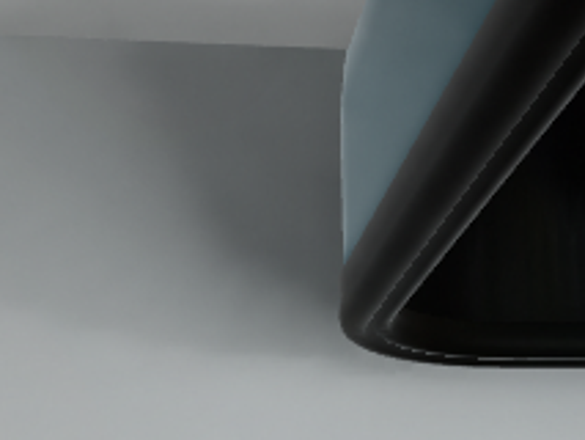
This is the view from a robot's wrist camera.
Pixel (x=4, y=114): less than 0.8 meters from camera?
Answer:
yes
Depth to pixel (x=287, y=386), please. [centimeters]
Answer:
approximately 44.8 centimeters
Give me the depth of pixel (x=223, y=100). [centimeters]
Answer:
approximately 47.4 centimeters
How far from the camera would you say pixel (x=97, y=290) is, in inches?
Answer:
approximately 17.8 inches
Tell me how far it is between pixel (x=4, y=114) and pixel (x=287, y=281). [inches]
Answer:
approximately 3.9 inches
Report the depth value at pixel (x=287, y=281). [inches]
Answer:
approximately 18.0 inches
